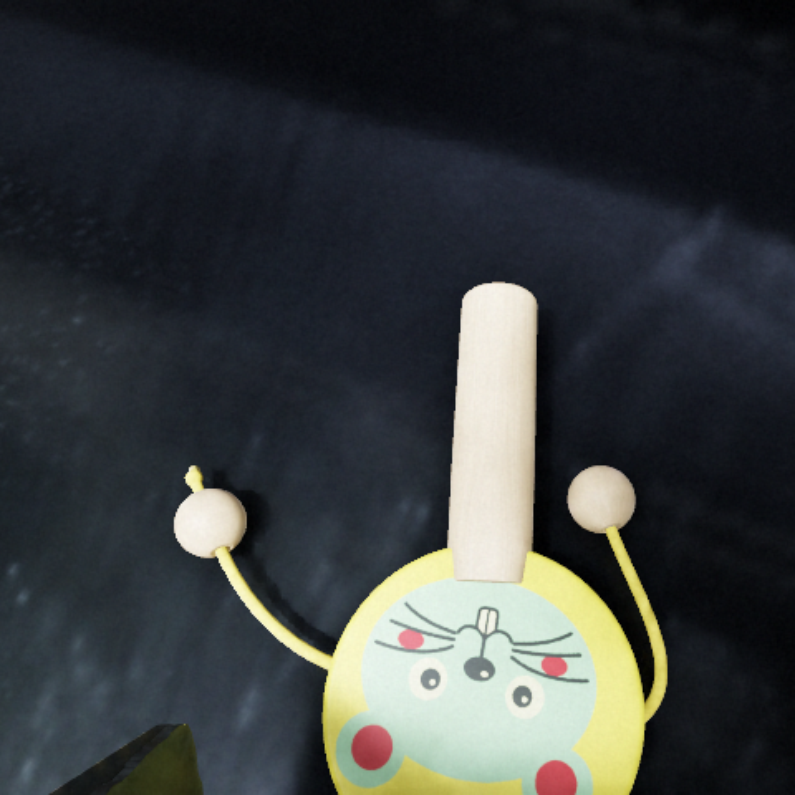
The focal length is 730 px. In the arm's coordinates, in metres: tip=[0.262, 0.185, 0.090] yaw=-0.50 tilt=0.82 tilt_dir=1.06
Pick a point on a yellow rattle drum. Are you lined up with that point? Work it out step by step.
Yellow rattle drum: pixel (519, 708)
Going straight down, the gripper lands at: (499, 768)
Gap right in the picture ≈ 0.002 m
Gap up in the picture ≈ 0.008 m
Picture right, in the arm's axes = (cos(yaw), sin(yaw)) = (cos(-0.50), sin(-0.50)) = (0.878, -0.479)
Picture up, in the arm's axes = (-sin(yaw), cos(yaw)) = (0.479, 0.878)
Move = gap right × picture right + gap up × picture up = 0.002 × (0.878, -0.479) + 0.008 × (0.479, 0.878) = (0.006, 0.006) m
New position = tip + move = (0.262, 0.185) + (0.006, 0.006) = (0.268, 0.191) m
Distance to move = √(0.006² + 0.006²) = 0.008 m
Lined up (within 0.02 m)? 0.008 < 0.02, so yes
